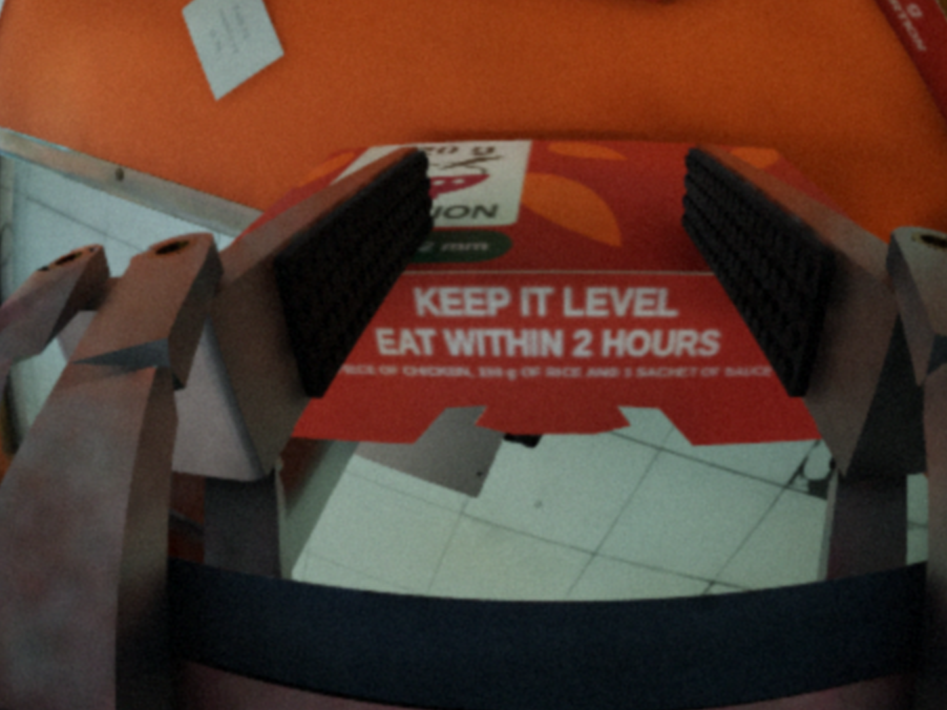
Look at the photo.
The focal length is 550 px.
Is the small white card located at <236, 17> beyond where the jaws end up after a 300 mm advance along their pointing direction?
A) Yes
B) No
B) No
How far in front of the tool tip does point <796, 154> sit along the gripper's pointing direction, ignoring sideways offset?
A) 74 mm
B) 134 mm
B) 134 mm
Point <796, 154>, relative to the gripper: left side or right side?
A) left
B) right
B) right
Vertically, in the tool's frame, how far is it from the tool tip's line to the small white card located at <236, 17>?
A) down 69 mm
B) up 69 mm
B) up 69 mm
How far is the small white card located at <236, 17> displaced sideways from the gripper fingers?
A) left 169 mm
B) right 169 mm
A) left 169 mm
